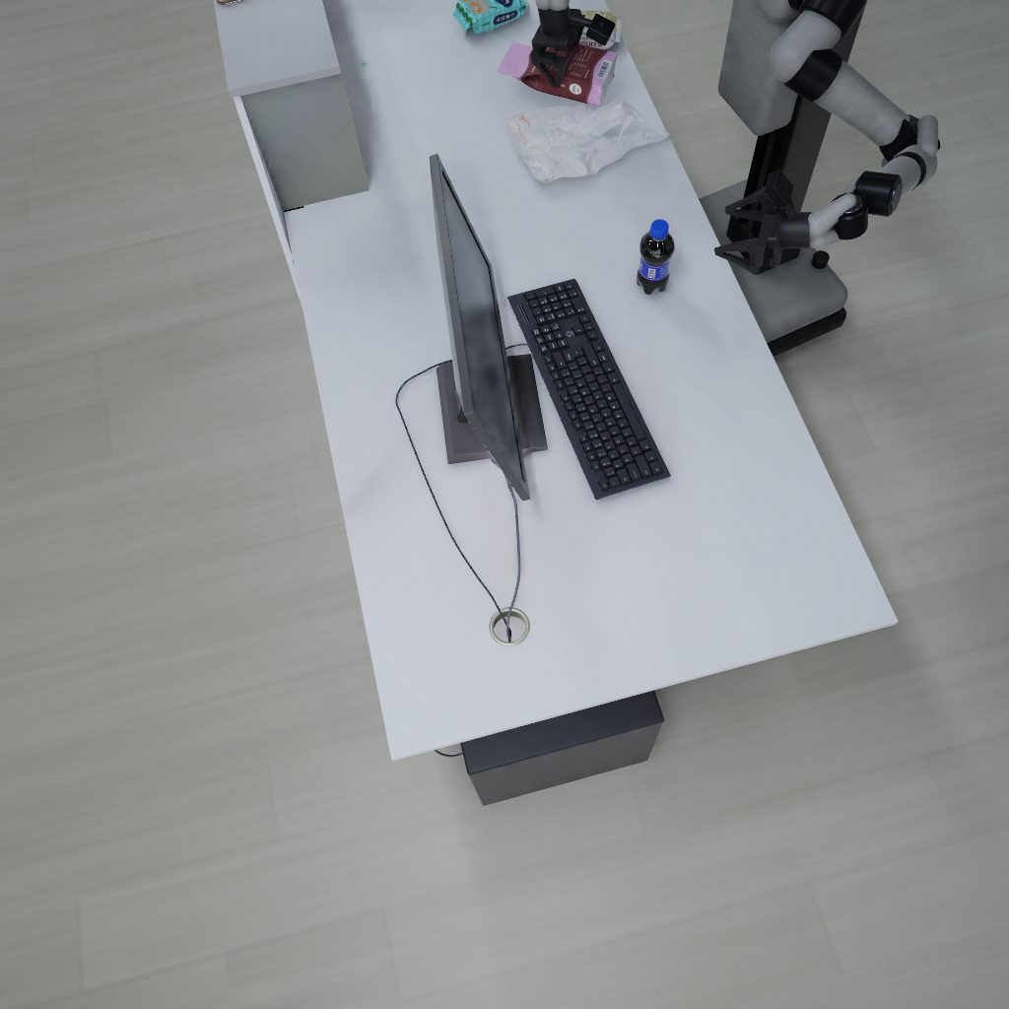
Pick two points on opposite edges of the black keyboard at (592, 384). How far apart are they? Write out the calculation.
True size ≈ 13.6 cm
Edge pixels: (552, 402), (621, 372)
Size in the image = √((621 - 552)² + (402 - 372)²) = 75 px
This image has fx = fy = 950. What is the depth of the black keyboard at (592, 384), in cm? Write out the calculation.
Depth = focal length · true size / size in the image = 950 · 13.6 / 75 = 172.3 cm
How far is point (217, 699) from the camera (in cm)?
222.5
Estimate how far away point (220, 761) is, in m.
2.160
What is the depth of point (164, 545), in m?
2.409
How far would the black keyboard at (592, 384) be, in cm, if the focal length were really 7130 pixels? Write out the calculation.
Depth = focal length · true size / size in the image = 7130 · 13.6 / 75 = 1292.9 cm
